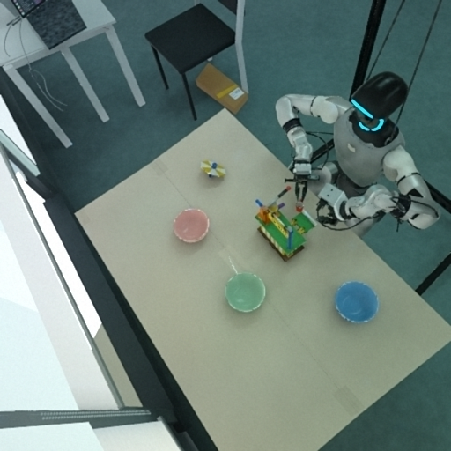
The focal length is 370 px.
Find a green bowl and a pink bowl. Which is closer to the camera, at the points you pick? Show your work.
Green bowl: at (242, 290), depth ~ 128.0 cm
Pink bowl: at (198, 224), depth ~ 141.0 cm
Compare the depths: 128.0 < 141.0
Closer to the camera: green bowl
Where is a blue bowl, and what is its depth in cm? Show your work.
Pixel: (359, 306)
Edges: (334, 301), (378, 301)
Size in the image = 378 - 334 = 44 px
Real size ~ 13.2 cm
Distance from the camera = focal length * real size / size in the image = 370 * 13.2 / 44 = 111.0 cm
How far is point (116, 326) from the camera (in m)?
1.896
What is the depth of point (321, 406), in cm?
110.3
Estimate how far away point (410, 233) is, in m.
2.111
